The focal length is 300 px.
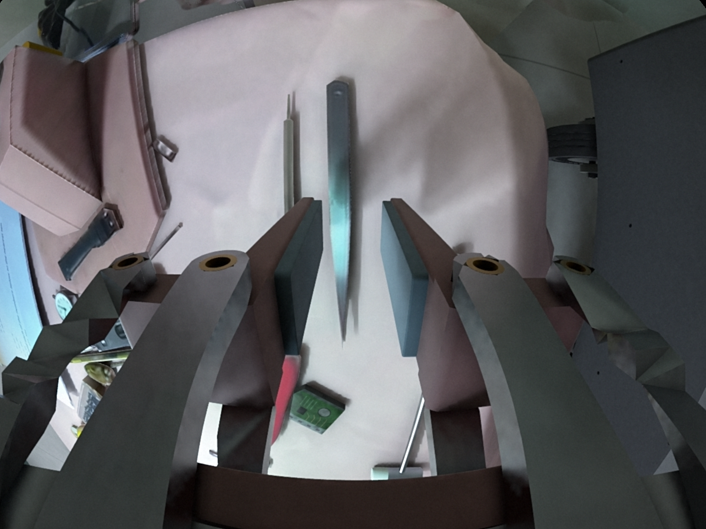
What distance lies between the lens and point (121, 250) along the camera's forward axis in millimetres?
123

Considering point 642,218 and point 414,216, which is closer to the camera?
point 414,216

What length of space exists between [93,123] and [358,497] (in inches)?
7.33

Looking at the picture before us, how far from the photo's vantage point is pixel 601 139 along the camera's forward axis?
0.23 meters

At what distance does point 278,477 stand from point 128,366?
0.054 feet

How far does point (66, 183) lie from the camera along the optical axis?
0.309 feet

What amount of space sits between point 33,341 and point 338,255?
9.86 inches

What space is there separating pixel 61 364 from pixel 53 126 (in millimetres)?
147

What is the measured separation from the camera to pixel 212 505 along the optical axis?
0.02 metres

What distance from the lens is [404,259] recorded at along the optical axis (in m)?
0.06

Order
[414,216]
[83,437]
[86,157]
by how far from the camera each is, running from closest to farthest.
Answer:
[83,437] → [414,216] → [86,157]

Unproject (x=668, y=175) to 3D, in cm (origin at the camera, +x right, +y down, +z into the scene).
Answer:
(27.4, -7.9, 15.3)

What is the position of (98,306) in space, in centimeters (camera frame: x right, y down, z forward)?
(-3.7, 0.6, 3.3)

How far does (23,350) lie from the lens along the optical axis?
0.14m

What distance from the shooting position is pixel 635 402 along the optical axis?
187mm

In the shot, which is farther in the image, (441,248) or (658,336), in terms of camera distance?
(441,248)

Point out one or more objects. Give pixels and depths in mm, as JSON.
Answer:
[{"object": "small green block", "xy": [308, 398], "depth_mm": 144}, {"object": "thin pin punch", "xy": [289, 176], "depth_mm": 117}, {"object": "steel tweezers", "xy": [341, 255], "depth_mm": 125}, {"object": "black clip", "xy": [82, 249], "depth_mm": 119}]

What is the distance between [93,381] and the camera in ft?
0.48
